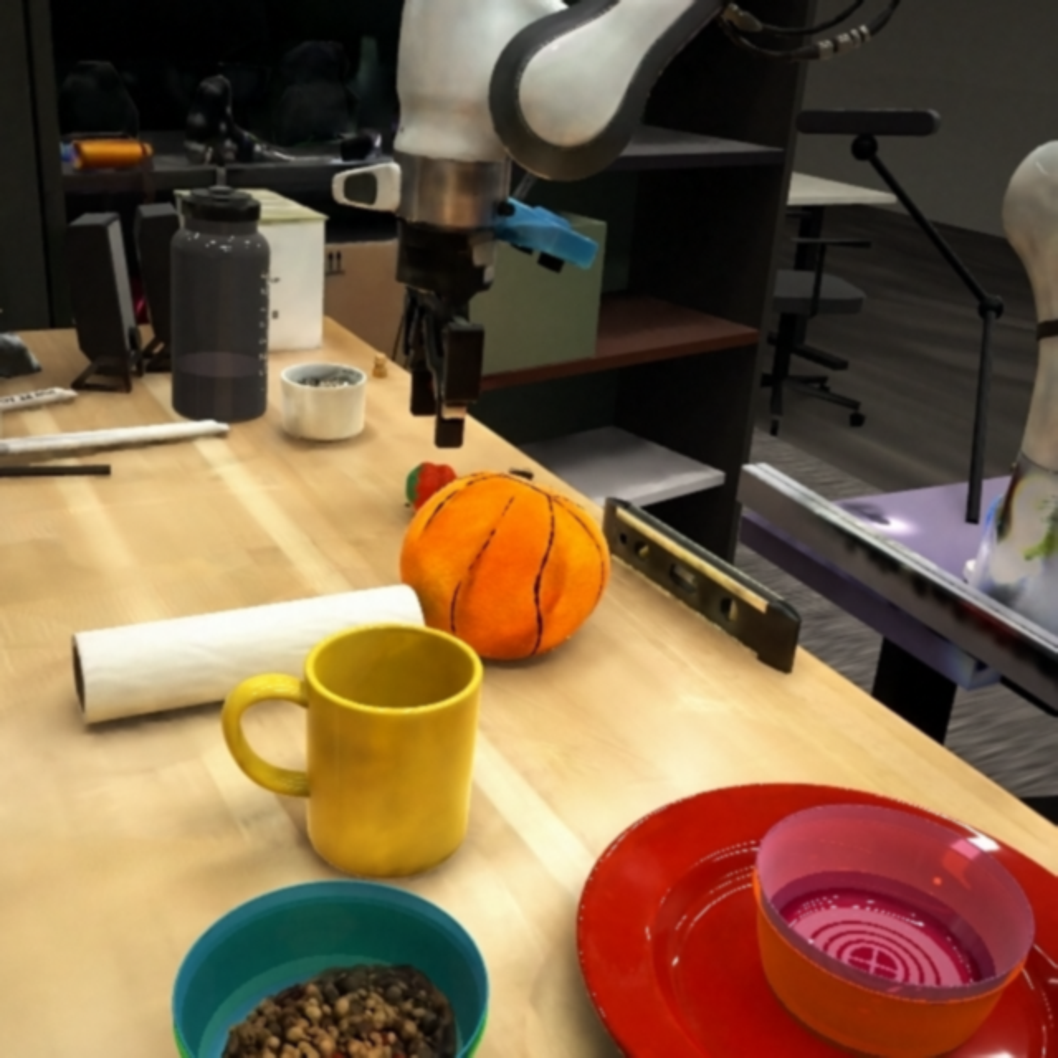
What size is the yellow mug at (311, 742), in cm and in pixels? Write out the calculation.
Actual span: about 12.1 cm
Edge pixels: (223, 733), (474, 760)
Apparent span = sqrt((474 - 223)^2 + (760 - 733)^2) = 252 px
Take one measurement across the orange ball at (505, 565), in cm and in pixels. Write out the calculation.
Actual span: about 13.3 cm
Edge pixels: (415, 515), (591, 613)
Apparent span = sqrt((591 - 415)^2 + (613 - 515)^2) = 201 px
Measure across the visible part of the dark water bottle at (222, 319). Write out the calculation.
Actual span: about 9.1 cm
Edge pixels: (170, 319), (269, 319)
Apparent span = 269 - 170 = 99 px
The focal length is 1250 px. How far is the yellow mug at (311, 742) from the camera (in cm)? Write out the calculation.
Distance from the camera = focal length * actual span / apparent span = 1250 * 12.1 / 252 = 60.0 cm
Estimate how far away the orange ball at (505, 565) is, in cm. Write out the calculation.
Distance from the camera = focal length * actual span / apparent span = 1250 * 13.3 / 201 = 82.7 cm
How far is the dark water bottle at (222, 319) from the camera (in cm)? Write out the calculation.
Distance from the camera = focal length * actual span / apparent span = 1250 * 9.1 / 99 = 114.9 cm
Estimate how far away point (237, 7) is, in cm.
215.8
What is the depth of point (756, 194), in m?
2.65
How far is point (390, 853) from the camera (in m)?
0.61
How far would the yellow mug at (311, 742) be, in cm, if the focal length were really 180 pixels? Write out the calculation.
Distance from the camera = focal length * actual span / apparent span = 180 * 12.1 / 252 = 8.6 cm
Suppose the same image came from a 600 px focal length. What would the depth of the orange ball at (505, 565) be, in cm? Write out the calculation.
Distance from the camera = focal length * actual span / apparent span = 600 * 13.3 / 201 = 39.7 cm
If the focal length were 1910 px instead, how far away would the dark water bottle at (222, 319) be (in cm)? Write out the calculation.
Distance from the camera = focal length * actual span / apparent span = 1910 * 9.1 / 99 = 175.6 cm
